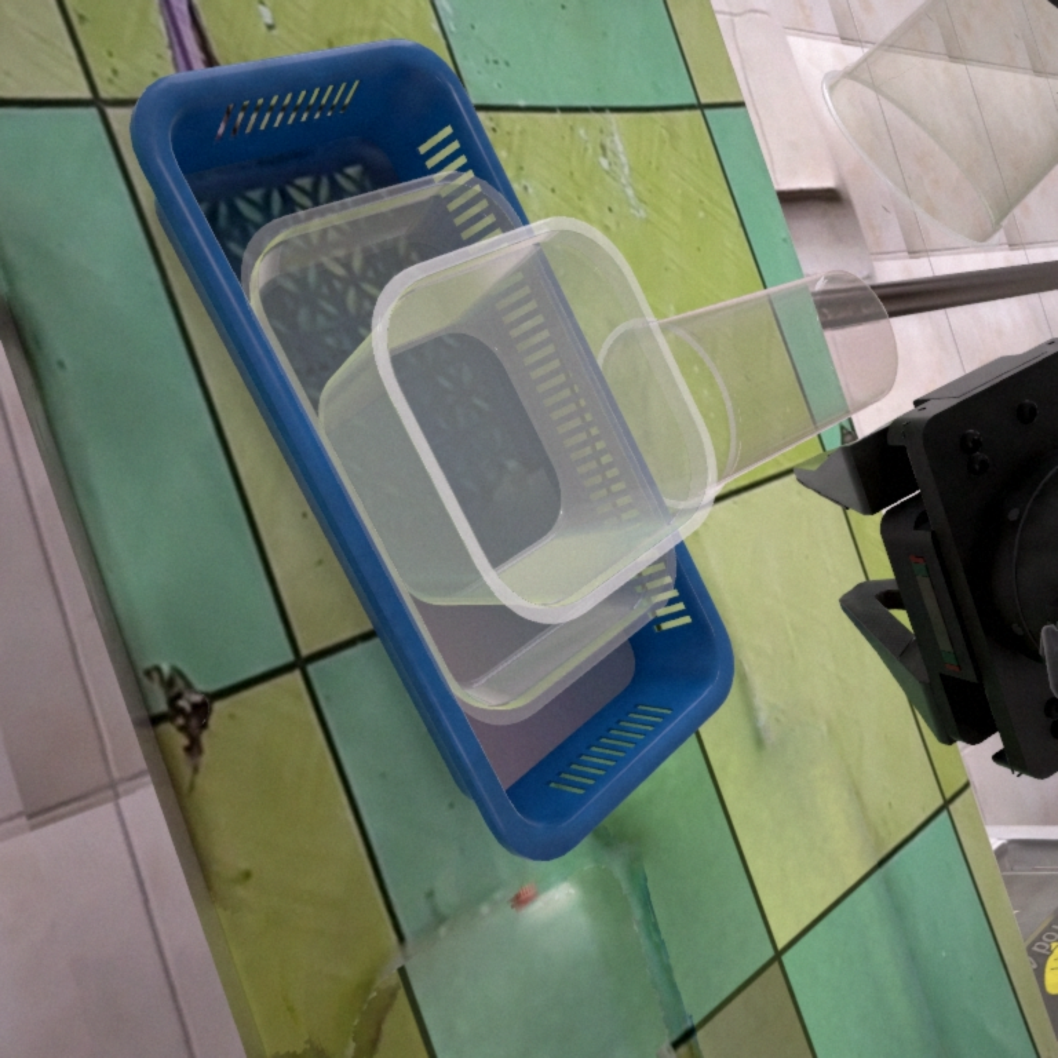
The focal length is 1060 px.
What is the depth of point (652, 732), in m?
0.468
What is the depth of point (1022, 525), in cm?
25.4
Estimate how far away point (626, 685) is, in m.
0.516
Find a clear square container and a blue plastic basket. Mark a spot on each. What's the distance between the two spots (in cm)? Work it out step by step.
Clear square container: at (492, 452), depth ≈ 47.6 cm
Blue plastic basket: at (407, 105), depth ≈ 47.4 cm
Offset across the image ≈ 16.0 cm
Depth offset = 47.6 − 47.4 = 0.2 cm
Total distance = √(offset across the image² + depth offset²) = √(16.0² + 0.2²) = 16.0 cm
